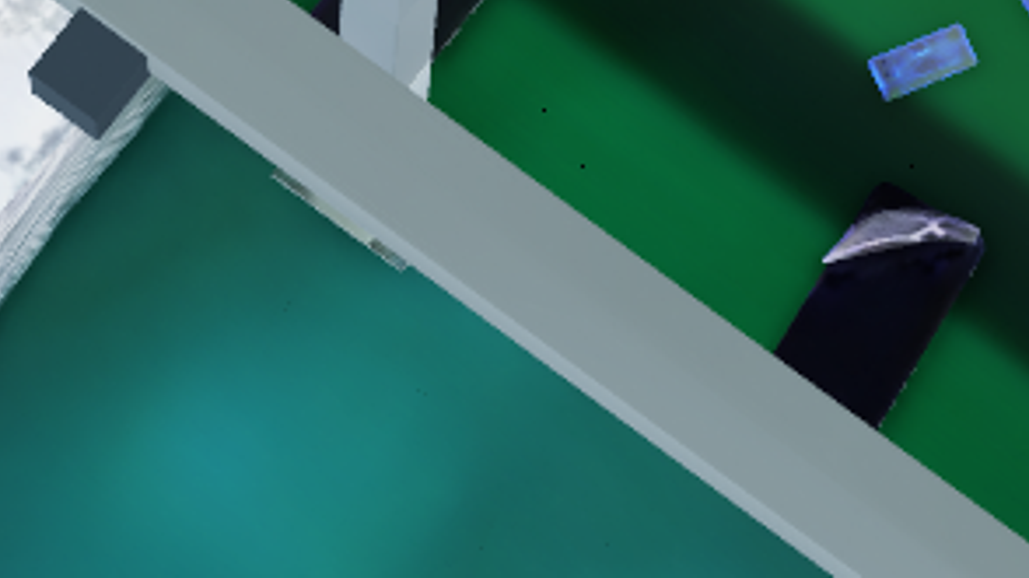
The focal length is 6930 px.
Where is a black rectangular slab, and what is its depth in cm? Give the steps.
Position in the image: (862, 369)
Opposite edges: (826, 269), (933, 333)
Size in the image = √((933 − 826)² + (333 − 269)²) = 125 px
True size ≈ 7.9 cm
Depth = focal length × true size ÷ size in the image = 6930 × 7.9 ÷ 125 = 438.0 cm
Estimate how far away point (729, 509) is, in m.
4.30
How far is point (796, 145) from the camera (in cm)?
438.4
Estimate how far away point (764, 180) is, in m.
4.38
